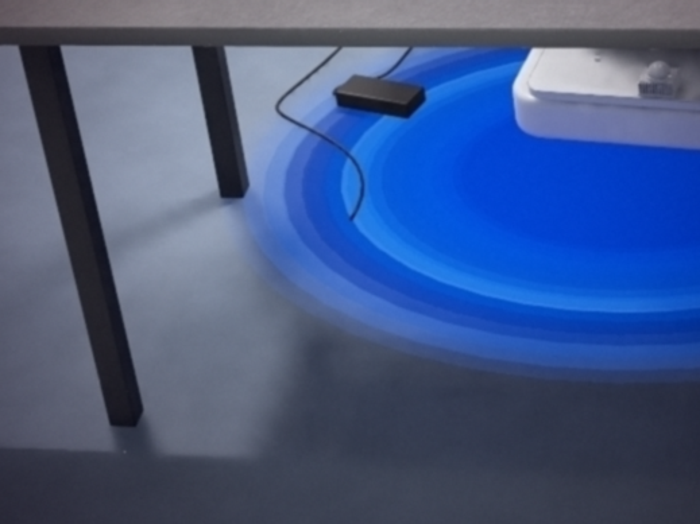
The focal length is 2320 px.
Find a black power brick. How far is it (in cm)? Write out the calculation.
Pixel: (401, 101)
Opposite edges: (337, 89), (422, 103)
Apparent span = sqrt((422 - 337)^2 + (103 - 89)^2) = 86 px
True span ≈ 16.7 cm
Depth = focal length * true span / apparent span = 2320 * 16.7 / 86 = 450.5 cm
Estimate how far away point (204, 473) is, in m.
3.592
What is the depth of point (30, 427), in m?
3.735
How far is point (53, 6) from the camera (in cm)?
327.6
